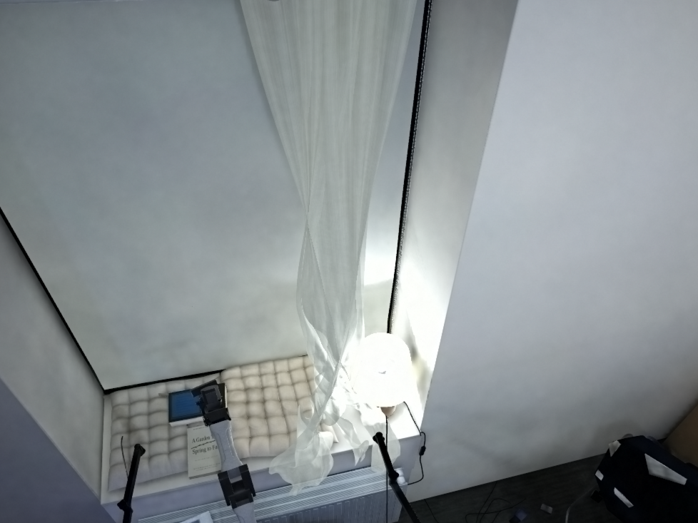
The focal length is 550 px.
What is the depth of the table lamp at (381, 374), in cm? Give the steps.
True size ≈ 27.7 cm
Opposite edges: (364, 401), (403, 341)
Size in the image = √((403 - 364)² + (401 - 341)²) = 72 px
Depth = focal length · true size / size in the image = 550 · 27.7 / 72 = 211.6 cm
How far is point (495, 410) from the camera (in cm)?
231.0
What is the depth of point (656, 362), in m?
2.39
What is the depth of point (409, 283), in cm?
204.1
